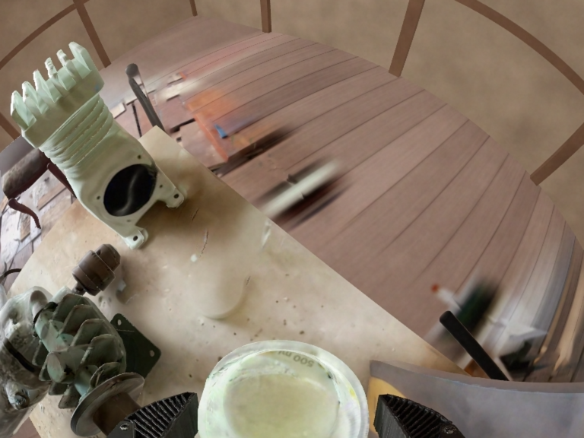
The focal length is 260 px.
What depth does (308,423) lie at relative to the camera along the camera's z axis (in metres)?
0.137

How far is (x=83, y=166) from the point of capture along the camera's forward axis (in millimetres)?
204

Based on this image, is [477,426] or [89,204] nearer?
[477,426]

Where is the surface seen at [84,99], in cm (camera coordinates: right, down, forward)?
(-18.7, -10.8, 15.9)

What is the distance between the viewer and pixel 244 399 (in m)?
0.144

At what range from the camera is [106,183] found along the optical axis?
0.230 m

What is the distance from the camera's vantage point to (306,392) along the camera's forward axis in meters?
0.148

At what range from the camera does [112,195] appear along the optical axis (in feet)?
0.796

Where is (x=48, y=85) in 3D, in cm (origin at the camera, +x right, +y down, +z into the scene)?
(-25.7, -14.1, 15.4)

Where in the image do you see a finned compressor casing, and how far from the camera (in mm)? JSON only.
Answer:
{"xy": [80, 139], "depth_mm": 189}

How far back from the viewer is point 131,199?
27.6 cm

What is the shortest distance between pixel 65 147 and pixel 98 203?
0.081 meters

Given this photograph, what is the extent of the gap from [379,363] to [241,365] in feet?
0.535

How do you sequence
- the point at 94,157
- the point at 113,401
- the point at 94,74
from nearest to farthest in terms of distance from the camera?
the point at 113,401 → the point at 94,74 → the point at 94,157

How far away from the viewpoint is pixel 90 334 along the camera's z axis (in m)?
0.162

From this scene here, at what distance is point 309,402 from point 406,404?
6.8 centimetres

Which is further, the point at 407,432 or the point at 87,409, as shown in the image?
the point at 87,409

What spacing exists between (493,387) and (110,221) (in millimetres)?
403
